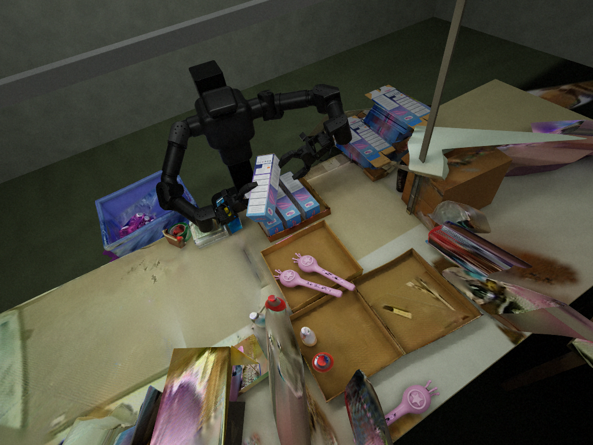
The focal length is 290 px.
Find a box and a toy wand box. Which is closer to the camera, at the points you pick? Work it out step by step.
Box: at (207, 375), depth: about 93.7 cm
Toy wand box: at (269, 180), depth: about 136.8 cm
Compare the depths: 93.7 < 136.8
Closer: box
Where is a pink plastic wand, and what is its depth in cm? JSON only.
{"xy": [285, 278], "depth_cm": 132.7}
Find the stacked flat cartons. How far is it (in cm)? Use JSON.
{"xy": [366, 140], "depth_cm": 177.8}
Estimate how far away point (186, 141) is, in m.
1.426
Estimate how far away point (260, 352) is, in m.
1.151
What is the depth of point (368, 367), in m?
1.122
